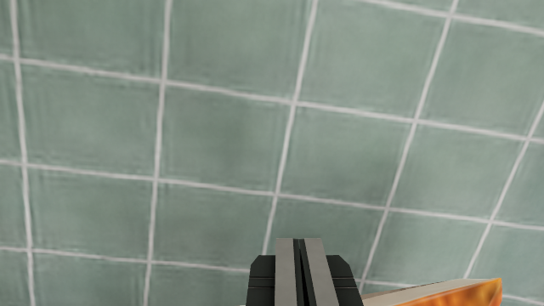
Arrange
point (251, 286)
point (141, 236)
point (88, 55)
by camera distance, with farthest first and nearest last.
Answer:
point (141, 236), point (88, 55), point (251, 286)

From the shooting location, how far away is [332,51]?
137mm

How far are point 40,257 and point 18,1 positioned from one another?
98 millimetres

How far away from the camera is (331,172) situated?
0.155 metres

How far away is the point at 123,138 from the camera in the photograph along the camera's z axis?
0.470ft

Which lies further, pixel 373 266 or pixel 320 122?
pixel 373 266

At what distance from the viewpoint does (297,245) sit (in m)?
0.112

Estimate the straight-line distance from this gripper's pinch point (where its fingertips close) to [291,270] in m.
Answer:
0.017

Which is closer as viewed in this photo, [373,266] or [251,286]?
[251,286]

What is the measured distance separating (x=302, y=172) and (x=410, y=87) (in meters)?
0.051

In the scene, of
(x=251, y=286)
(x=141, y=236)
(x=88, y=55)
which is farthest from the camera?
(x=141, y=236)

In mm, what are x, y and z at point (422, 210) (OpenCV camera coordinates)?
(63, 24, 164)

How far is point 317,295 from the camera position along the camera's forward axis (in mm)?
91

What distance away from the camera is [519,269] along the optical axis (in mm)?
180

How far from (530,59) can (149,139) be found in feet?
0.465

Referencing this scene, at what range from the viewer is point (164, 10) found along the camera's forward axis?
0.128 meters

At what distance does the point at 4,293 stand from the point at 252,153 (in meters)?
0.122

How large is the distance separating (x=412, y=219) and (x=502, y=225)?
0.135ft

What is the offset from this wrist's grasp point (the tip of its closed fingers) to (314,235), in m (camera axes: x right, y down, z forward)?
(0.010, -0.002, 0.051)

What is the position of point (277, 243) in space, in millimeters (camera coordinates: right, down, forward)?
(2, 26, 113)

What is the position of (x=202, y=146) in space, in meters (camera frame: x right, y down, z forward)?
(-0.026, -0.002, 0.147)

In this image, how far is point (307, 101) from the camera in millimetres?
143

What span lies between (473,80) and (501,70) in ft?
0.034

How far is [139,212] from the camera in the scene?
0.155 m

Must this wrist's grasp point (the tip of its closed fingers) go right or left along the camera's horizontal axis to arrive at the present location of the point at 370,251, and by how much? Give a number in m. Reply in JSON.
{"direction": "right", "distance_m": 0.035}

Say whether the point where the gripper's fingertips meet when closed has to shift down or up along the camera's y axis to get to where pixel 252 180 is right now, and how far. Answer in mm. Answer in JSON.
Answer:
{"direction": "up", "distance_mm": 26}

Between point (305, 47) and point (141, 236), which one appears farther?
point (141, 236)
